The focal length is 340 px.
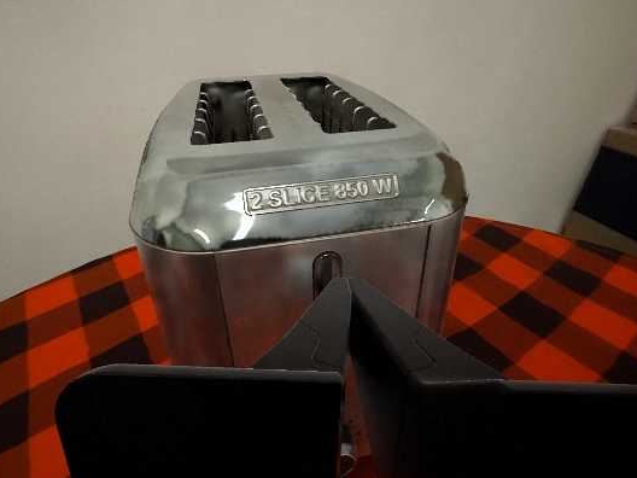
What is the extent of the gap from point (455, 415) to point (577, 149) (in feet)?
2.845

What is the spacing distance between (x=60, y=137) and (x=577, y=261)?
59.2 cm

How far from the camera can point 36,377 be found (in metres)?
0.257

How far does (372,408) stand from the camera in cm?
7.7

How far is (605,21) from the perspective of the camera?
1.844 feet

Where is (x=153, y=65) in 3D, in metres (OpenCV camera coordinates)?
(-0.189, -0.199, 0.372)

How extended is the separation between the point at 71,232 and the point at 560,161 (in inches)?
34.67

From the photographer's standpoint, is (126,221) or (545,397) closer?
(545,397)

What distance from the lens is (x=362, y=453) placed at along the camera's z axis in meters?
0.200

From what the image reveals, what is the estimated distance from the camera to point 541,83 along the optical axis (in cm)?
58.7

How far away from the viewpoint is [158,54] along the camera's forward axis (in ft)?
1.207

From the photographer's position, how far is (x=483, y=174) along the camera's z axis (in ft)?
2.163

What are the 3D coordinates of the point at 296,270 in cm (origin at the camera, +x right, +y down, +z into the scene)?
(-0.9, 1.2, 12.8)

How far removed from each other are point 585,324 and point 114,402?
1.238ft

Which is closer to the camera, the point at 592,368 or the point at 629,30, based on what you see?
the point at 592,368

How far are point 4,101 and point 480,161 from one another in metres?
0.698

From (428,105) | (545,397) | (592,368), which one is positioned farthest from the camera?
(428,105)

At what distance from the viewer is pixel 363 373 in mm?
83

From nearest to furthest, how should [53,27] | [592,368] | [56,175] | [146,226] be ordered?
1. [146,226]
2. [592,368]
3. [53,27]
4. [56,175]

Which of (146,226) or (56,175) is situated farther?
(56,175)

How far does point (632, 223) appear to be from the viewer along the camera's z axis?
2.331 feet

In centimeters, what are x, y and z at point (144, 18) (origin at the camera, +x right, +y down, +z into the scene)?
(-18.7, -23.6, 34.5)

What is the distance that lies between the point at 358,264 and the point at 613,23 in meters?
0.738
